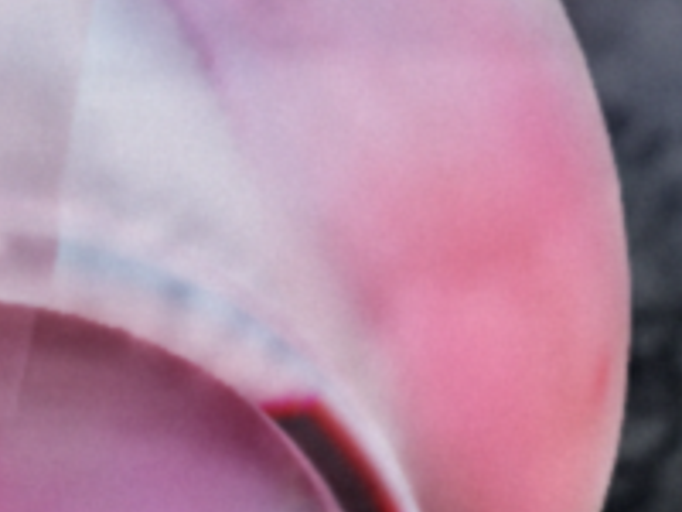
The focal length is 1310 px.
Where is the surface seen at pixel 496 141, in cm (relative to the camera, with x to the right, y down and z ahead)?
(0.9, -0.7, 8.7)

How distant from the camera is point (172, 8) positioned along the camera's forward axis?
0.075 metres

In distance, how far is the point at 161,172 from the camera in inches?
2.88

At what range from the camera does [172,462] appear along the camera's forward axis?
0.248 ft

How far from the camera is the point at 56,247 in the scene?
0.210 ft

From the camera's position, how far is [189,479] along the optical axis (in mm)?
76

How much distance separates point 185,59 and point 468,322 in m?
0.024

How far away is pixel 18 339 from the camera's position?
2.80 inches

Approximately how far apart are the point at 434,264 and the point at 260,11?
1.8 cm

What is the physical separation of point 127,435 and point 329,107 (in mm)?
22

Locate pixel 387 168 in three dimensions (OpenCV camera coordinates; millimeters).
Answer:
(3, -5, 80)

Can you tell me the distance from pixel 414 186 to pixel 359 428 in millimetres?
17

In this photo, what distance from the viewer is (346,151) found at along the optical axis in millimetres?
78

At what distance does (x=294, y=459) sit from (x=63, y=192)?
2.0cm

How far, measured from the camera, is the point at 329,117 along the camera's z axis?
3.07 inches

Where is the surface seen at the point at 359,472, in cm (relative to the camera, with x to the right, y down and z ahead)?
(0.1, 1.2, 7.1)

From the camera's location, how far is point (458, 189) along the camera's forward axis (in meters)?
0.083
